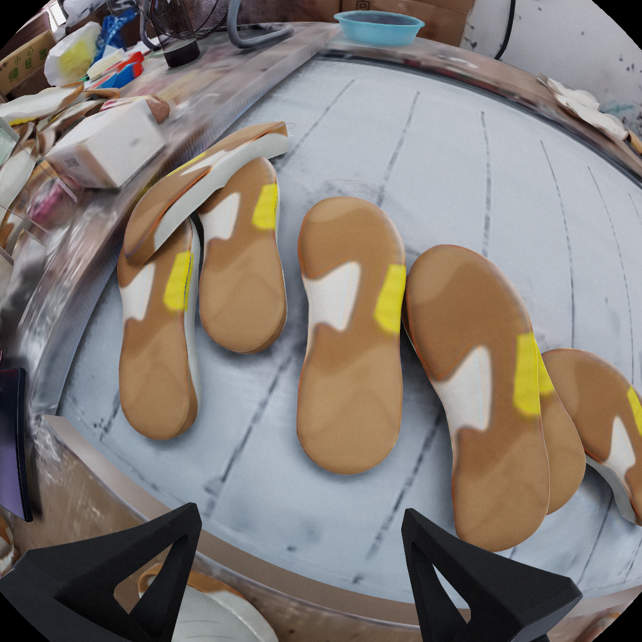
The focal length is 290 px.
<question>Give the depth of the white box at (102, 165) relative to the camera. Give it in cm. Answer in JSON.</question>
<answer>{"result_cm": 23.0}</answer>
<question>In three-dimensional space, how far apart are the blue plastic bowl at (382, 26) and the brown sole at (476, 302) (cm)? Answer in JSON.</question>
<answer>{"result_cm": 67.9}</answer>
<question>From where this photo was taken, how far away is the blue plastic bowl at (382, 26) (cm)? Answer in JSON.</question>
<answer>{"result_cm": 39.7}</answer>
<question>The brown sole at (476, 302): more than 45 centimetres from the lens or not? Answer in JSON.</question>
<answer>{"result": false}</answer>
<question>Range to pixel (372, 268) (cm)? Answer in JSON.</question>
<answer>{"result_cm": 23.5}</answer>
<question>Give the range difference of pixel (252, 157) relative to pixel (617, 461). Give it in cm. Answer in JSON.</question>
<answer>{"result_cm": 15.7}</answer>
